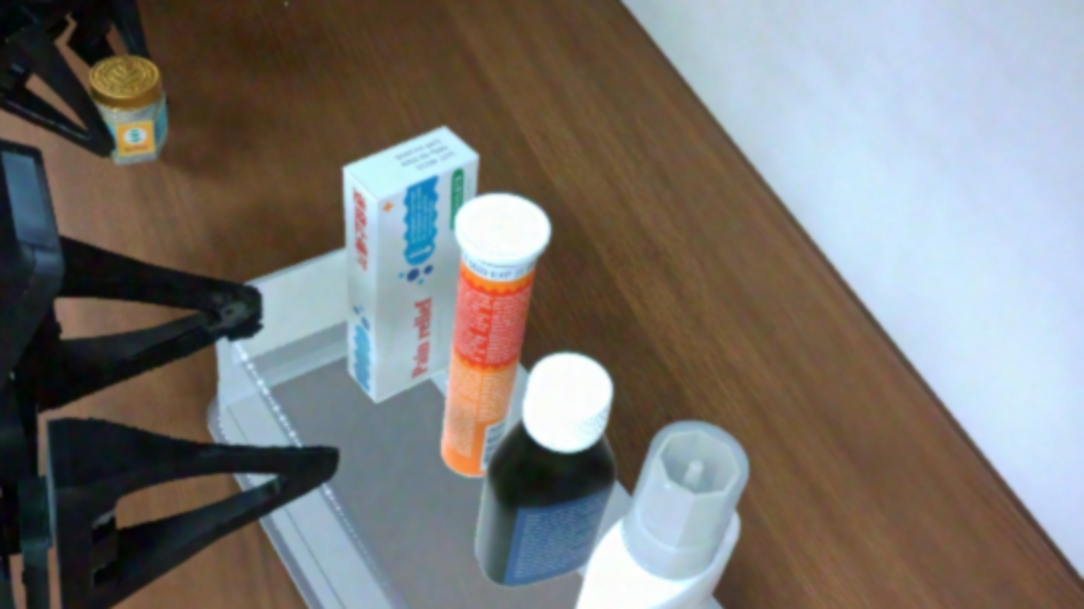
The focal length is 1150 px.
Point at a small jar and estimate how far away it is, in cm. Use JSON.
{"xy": [138, 140], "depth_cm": 66.5}
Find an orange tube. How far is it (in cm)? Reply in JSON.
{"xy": [482, 348], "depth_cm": 44.2}
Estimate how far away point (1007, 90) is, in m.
0.59
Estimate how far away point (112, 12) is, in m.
0.66
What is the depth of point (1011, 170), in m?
0.60
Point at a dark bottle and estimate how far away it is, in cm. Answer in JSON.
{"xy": [536, 534], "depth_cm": 43.5}
